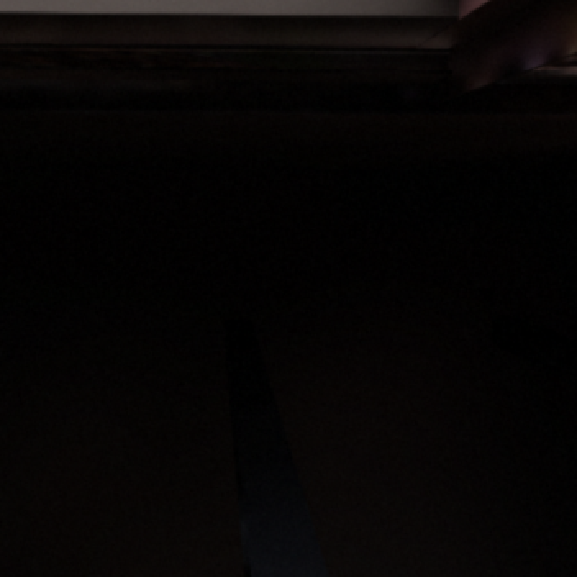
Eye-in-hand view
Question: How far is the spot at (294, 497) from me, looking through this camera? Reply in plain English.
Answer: 620 mm or so.

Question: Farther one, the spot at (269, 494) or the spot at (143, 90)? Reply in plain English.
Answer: It's the spot at (269, 494).

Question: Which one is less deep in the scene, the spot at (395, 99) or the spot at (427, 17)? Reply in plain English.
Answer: The nearer one is the spot at (427, 17).

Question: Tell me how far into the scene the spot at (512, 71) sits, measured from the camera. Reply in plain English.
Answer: About 266 mm from the camera.

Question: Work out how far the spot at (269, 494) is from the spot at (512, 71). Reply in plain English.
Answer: My estimate is 429 mm.

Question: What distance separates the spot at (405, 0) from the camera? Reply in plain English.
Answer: About 273 mm from the camera.

